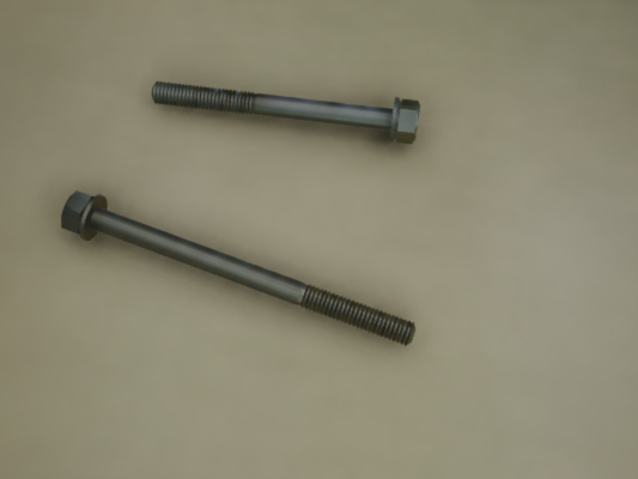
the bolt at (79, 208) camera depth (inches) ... 5.1
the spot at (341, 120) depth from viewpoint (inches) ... 5.5
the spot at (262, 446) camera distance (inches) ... 4.9
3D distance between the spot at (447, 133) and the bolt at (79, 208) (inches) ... 3.0
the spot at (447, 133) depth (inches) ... 5.7
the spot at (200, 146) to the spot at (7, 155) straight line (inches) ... 1.6
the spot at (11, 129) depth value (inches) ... 5.7
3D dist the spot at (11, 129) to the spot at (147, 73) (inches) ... 1.2
